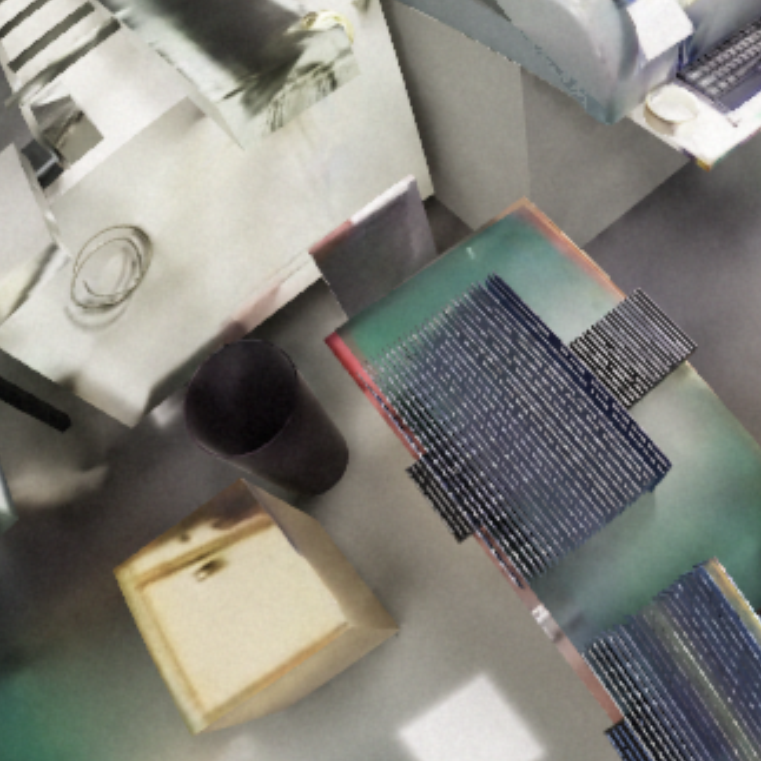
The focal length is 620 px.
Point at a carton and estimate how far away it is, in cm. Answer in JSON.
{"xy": [210, 597], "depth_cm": 99.1}
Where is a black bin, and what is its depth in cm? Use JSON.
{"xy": [288, 434], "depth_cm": 108.7}
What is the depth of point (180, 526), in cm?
105.4
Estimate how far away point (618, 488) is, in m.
0.69
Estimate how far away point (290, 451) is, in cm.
113.8
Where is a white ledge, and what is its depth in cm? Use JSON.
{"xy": [724, 137], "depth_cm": 71.2}
